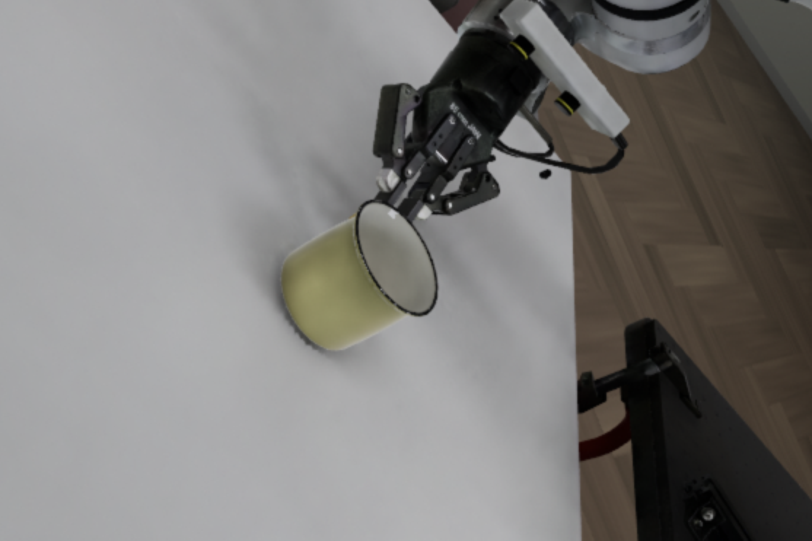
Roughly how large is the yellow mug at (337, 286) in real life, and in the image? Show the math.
True span ~ 12.2 cm
Edges: (288, 311), (425, 243)
Apparent span = sqrt((425 - 288)**2 + (311 - 243)**2) = 153 px
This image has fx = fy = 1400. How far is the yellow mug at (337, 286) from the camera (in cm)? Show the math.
Distance = focal length * true span / apparent span = 1400 * 12.2 / 153 = 111.6 cm
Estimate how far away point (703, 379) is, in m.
1.560
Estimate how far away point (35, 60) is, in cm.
94.5
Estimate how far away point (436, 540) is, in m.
1.090
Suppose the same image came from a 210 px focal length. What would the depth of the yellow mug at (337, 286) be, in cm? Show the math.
Distance = focal length * true span / apparent span = 210 * 12.2 / 153 = 16.7 cm
